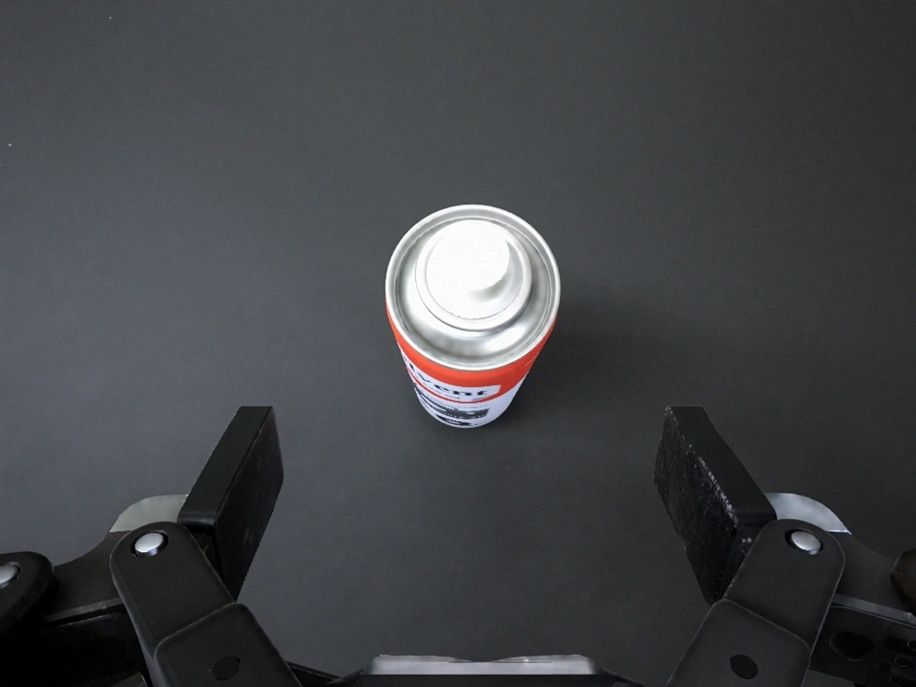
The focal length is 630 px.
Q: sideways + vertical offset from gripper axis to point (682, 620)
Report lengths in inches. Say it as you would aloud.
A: Right four inches, down six inches
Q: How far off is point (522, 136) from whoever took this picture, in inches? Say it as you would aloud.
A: Fourteen inches
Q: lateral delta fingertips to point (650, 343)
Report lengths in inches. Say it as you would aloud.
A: Right four inches
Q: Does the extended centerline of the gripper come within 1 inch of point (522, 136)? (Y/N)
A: N
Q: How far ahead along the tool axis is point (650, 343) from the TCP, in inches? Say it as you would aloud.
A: Six inches
